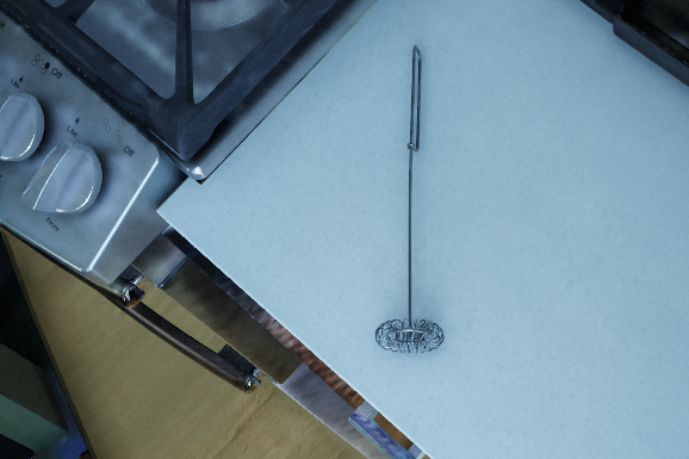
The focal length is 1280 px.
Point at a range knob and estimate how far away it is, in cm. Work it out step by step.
Position in the image: (67, 168)
Endpoints: (49, 211), (89, 147)
Apparent size = √((89 − 49)² + (211 − 147)²) = 75 px
Real size ≈ 5.4 cm
Depth = focal length × real size ÷ apparent size = 1280 × 5.4 ÷ 75 = 92.2 cm
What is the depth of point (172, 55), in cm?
101.1
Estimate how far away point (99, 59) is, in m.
0.93
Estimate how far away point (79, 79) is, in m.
0.97
